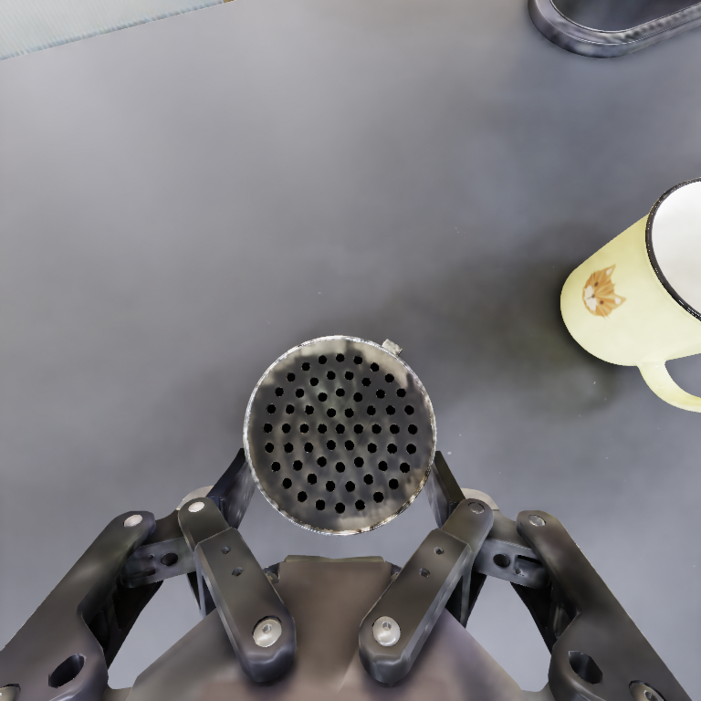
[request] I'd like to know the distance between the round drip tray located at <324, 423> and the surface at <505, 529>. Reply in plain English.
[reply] Around 3.2 inches, point to point.
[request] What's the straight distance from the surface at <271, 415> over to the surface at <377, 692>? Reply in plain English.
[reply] Around 4.1 inches.
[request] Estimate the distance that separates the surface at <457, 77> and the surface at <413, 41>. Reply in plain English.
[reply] 2.4 inches
